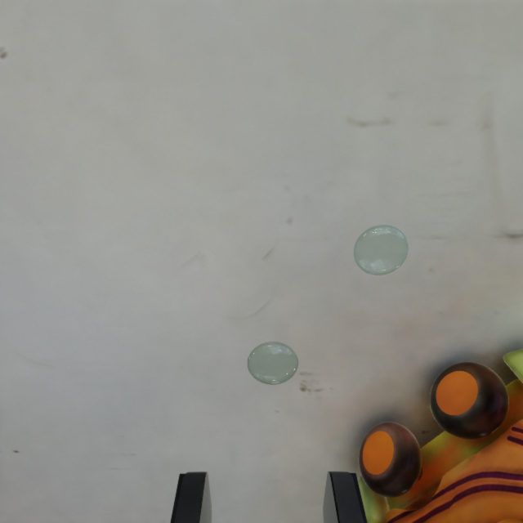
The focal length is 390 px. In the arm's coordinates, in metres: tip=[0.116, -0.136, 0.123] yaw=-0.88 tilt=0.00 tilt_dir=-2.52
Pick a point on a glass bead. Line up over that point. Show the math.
Glass bead: at (377, 248)
Going straight down, the gripper lands at: (266, 373)
Gap right in the picture ≈ 0.036 m
Gap up in the picture ≈ 0.055 m
Picture right, in the arm's axes = (cos(yaw), sin(yaw)) = (cos(-0.88), sin(-0.88)) = (0.637, -0.771)
Picture up, in the arm's axes = (-sin(yaw), cos(yaw)) = (0.771, 0.637)
Move = gap right × picture right + gap up × picture up = 0.036 × (0.637, -0.771) + 0.055 × (0.771, 0.637) = (0.065, 0.007) m
New position = tip + move = (0.116, -0.136) + (0.065, 0.007) = (0.181, -0.129) m
Length of the move = √(0.065² + 0.007²) = 0.065 m
Lined up already (within 0.02 m)? 0.065 ≥ 0.02, so no
